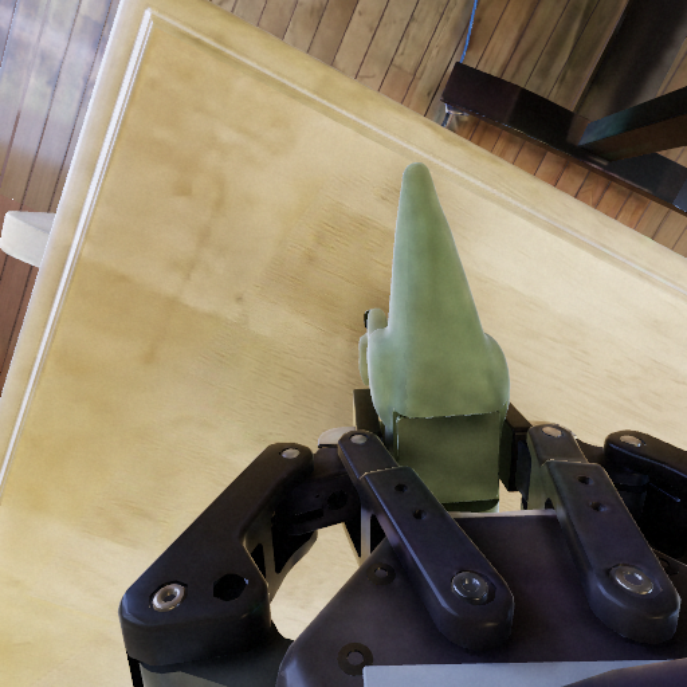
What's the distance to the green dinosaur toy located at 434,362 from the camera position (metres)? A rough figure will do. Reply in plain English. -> The camera is separated from the green dinosaur toy located at 434,362 by 0.12 m.
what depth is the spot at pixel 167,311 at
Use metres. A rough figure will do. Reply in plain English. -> Measured from the camera, the spot at pixel 167,311 is 0.19 m away.
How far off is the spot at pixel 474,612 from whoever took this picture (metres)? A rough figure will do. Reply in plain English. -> In this image, the depth of the spot at pixel 474,612 is roughly 0.06 m.
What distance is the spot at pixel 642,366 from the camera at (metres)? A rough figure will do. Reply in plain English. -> From where the picture was taken, the spot at pixel 642,366 is about 0.20 m away.
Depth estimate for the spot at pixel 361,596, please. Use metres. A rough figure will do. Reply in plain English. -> The photo places the spot at pixel 361,596 at a depth of 0.08 m.
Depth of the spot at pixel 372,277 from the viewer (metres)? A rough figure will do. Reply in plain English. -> The distance between the lens and the spot at pixel 372,277 is 0.19 m.
